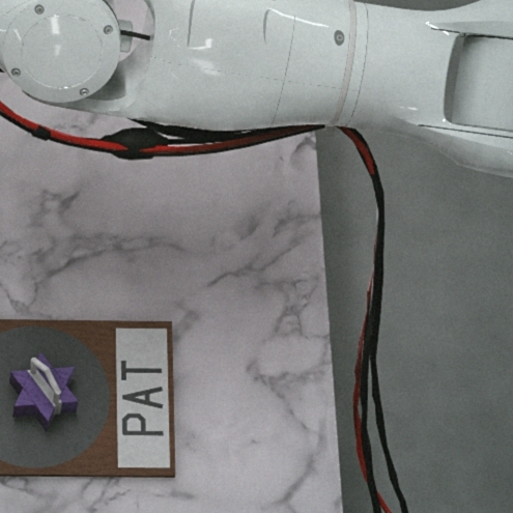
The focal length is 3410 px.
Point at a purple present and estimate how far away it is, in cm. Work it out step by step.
Position in the image: (44, 400)
Edge pixels: (40, 353), (47, 430)
Size in pixels = sqrt((47 - 40)^2 + (430 - 353)^2) = 77 px
True size: about 5.4 cm
Depth = focal length * true size / size in pixels = 3410 * 5.4 / 77 = 239.1 cm
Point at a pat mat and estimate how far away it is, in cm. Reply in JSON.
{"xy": [111, 418], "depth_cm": 238.0}
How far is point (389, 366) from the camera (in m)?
3.22
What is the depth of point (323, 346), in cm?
242.0
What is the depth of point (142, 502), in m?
2.36
